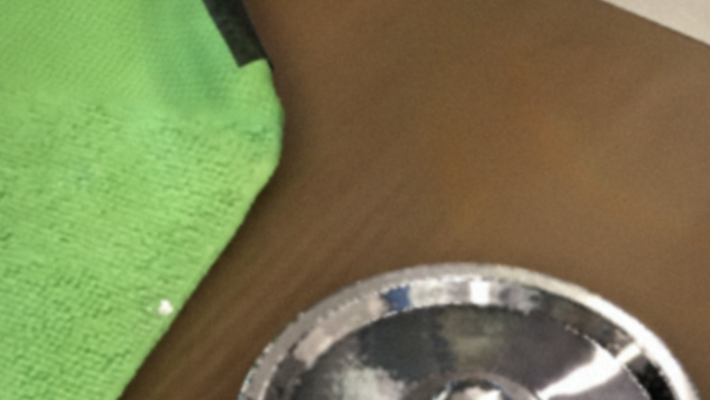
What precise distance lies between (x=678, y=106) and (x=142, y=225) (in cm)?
13.2

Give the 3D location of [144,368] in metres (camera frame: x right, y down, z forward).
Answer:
(-0.045, 0.036, 0.520)

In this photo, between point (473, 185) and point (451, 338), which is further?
point (473, 185)

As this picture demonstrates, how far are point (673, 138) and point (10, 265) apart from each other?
15.7 cm

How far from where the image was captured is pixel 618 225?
55.2 centimetres

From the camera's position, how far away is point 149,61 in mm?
585

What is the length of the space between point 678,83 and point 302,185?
0.10 metres

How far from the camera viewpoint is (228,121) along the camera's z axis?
0.56 m

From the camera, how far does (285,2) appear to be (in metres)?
0.60

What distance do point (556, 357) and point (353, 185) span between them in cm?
6.9

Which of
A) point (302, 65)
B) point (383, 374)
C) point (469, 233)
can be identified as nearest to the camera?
point (383, 374)

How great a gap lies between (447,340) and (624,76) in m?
0.10

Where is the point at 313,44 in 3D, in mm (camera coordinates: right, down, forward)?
(-10, -38, 594)

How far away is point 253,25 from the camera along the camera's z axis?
22.90 inches

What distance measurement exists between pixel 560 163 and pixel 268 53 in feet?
0.26

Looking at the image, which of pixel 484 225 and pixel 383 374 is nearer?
pixel 383 374

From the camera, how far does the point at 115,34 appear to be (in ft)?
1.94

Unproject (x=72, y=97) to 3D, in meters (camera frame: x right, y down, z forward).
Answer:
(-0.067, -0.024, 0.574)

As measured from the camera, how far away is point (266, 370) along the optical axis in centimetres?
51.4

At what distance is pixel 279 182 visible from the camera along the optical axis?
1.838 ft

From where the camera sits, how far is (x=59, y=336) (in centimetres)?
52.1

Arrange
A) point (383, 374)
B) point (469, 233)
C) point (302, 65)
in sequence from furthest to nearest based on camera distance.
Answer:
1. point (302, 65)
2. point (469, 233)
3. point (383, 374)

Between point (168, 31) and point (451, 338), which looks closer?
point (451, 338)
